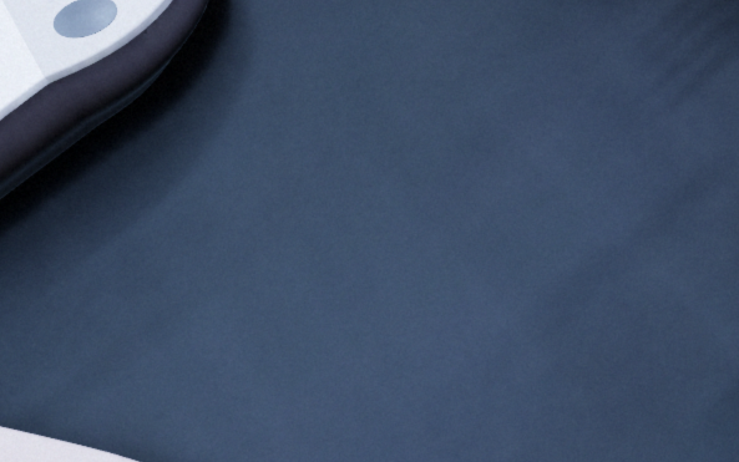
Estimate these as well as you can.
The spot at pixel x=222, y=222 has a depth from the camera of 12.6 inches.
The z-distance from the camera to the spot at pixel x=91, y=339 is 12.5 inches.
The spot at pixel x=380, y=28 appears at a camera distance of 13.0 inches.
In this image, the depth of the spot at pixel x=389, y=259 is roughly 11.5 inches.
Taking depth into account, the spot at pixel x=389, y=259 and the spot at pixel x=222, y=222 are 1.7 inches apart.
